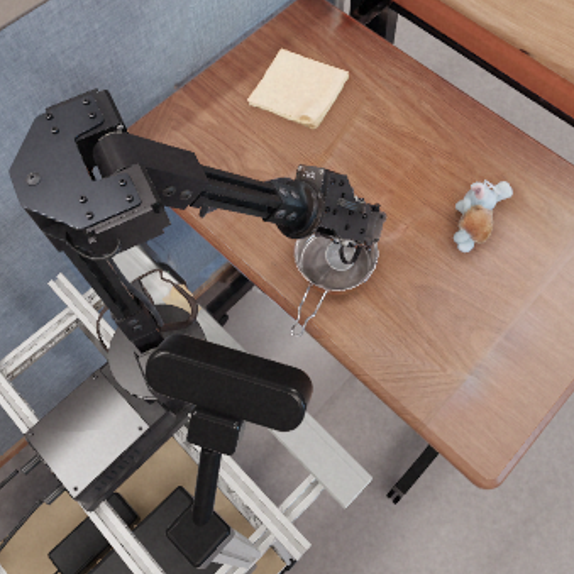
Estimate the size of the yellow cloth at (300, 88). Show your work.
Actual span ≈ 10.5 cm
Edge pixels: (264, 74), (333, 101)
Span in the image = √((333 − 264)² + (101 − 74)²) = 74 px
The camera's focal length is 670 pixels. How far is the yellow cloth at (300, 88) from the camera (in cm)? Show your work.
Depth = focal length × actual span / span in the image = 670 × 10.5 / 74 = 95.1 cm
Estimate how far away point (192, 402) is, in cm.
36.0
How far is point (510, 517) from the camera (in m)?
1.262
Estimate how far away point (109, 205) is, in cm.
37.9
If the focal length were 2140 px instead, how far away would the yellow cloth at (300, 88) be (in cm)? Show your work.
Depth = focal length × actual span / span in the image = 2140 × 10.5 / 74 = 303.6 cm
